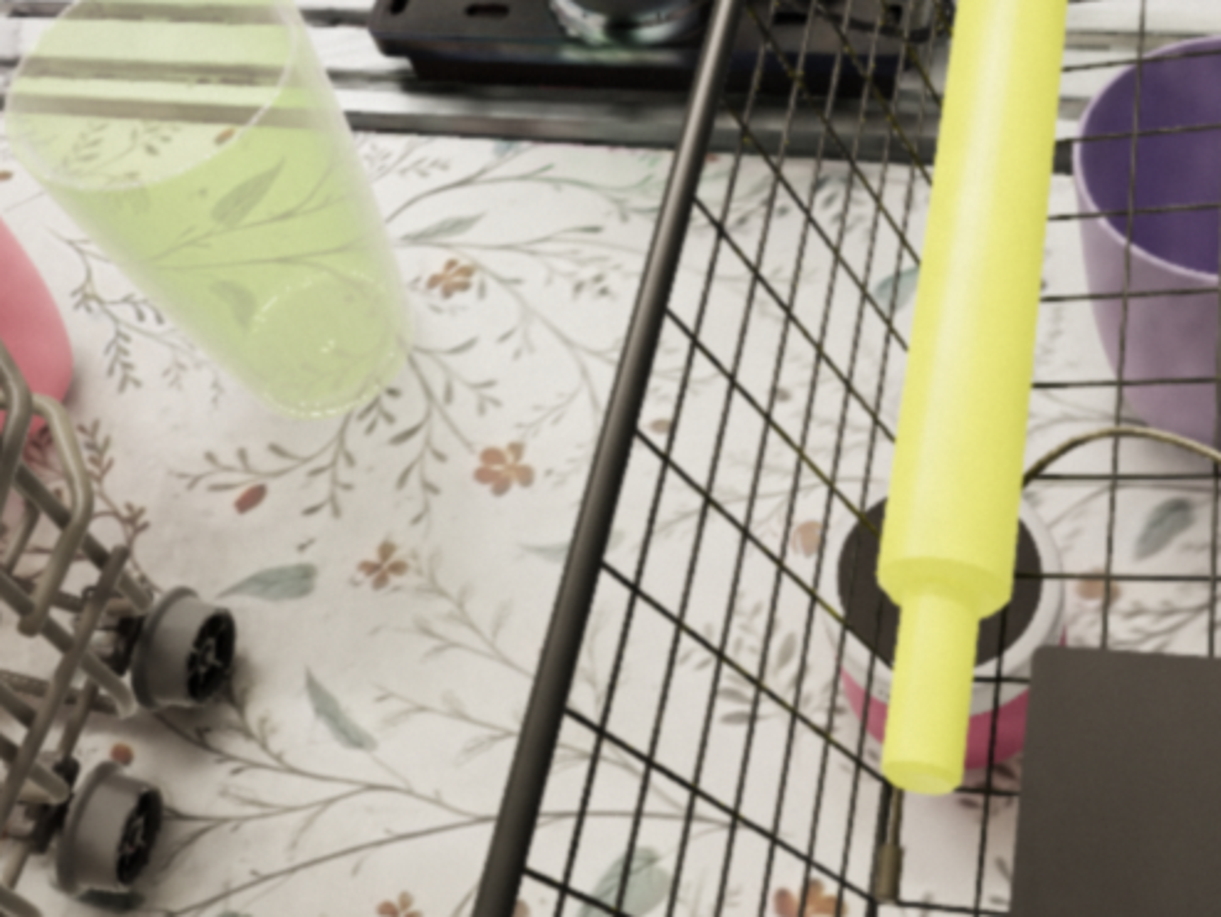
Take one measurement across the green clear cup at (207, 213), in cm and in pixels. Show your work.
Real size ≈ 7.8 cm
Edge pixels: (131, 284), (336, 95)
Size in the image = √((336 - 131)² + (284 - 95)²) = 279 px
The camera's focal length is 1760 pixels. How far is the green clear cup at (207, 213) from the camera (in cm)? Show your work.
Depth = focal length · real size / size in the image = 1760 · 7.8 / 279 = 49.2 cm
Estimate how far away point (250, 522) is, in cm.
55.1
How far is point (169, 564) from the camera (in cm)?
54.8
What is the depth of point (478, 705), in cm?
50.0
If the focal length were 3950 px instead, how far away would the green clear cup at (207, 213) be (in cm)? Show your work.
Depth = focal length · real size / size in the image = 3950 · 7.8 / 279 = 110.4 cm
